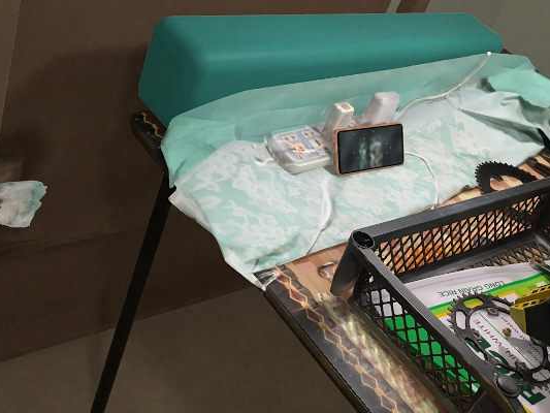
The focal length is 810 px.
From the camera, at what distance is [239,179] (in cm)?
115.3

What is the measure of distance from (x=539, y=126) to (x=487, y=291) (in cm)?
55.7

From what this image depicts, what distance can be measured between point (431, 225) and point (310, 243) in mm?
168

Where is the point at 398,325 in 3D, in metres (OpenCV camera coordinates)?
(0.158, 0.152, 1.030)

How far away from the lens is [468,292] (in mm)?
1145

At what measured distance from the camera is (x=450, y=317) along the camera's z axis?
1.090 m

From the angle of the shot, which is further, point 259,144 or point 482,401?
point 259,144

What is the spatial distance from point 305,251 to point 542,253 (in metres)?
0.434

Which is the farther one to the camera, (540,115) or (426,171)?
(540,115)

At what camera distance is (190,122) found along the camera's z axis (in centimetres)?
117.1

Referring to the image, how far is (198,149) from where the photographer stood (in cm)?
118.2

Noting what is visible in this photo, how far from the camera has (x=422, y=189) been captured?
1336 millimetres

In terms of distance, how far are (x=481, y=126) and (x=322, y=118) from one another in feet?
1.230

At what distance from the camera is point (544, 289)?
107.7 cm

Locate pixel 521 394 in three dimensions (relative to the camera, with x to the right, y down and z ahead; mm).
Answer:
(309, 236, 1008)

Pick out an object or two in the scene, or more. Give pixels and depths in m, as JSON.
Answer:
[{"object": "power strip", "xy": [311, 148], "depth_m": 1.284}, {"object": "phone", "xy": [383, 139], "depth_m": 1.349}, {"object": "black chainring", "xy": [483, 173], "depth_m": 1.454}, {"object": "large white charger", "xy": [382, 104], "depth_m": 1.323}, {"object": "grey chainring", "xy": [468, 331], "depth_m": 1.072}, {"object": "small white charger", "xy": [345, 112], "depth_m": 1.279}]

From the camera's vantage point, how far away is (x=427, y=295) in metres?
1.104

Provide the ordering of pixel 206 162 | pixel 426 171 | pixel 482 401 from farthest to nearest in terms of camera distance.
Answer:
pixel 426 171
pixel 206 162
pixel 482 401
